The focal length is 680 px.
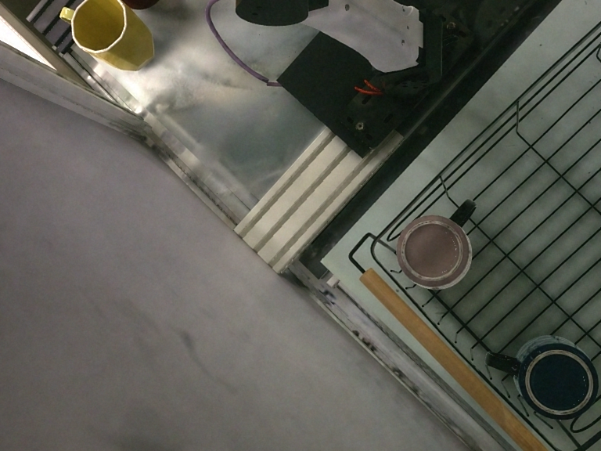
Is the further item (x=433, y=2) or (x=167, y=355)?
(x=433, y=2)

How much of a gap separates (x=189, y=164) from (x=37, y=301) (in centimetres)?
63.4

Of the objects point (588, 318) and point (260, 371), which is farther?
point (588, 318)

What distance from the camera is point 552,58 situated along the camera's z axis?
2.885 feet

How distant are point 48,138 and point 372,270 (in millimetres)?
348

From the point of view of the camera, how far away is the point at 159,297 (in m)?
0.510

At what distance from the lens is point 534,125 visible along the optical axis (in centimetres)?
87.7

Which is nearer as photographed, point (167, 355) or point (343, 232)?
point (167, 355)

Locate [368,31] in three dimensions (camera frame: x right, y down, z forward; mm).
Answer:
(68, -191, 672)

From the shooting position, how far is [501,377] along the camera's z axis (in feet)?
2.817

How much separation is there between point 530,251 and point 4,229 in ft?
2.148

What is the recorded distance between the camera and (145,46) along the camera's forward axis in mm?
961

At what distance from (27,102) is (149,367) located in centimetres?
42.4

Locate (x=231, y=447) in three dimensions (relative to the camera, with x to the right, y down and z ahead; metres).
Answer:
(-0.040, 0.128, 0.391)

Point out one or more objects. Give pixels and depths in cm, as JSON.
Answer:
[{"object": "yellow mug", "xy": [111, 37], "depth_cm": 100.1}, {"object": "dark blue cup", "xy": [543, 380], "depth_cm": 74.5}, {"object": "black wire dish rack", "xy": [498, 410], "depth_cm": 66.6}, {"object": "dusty pink cup", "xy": [429, 249], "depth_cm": 78.5}]

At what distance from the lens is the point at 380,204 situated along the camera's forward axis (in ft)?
2.999

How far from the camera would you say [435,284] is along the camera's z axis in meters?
0.779

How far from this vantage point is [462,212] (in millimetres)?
797
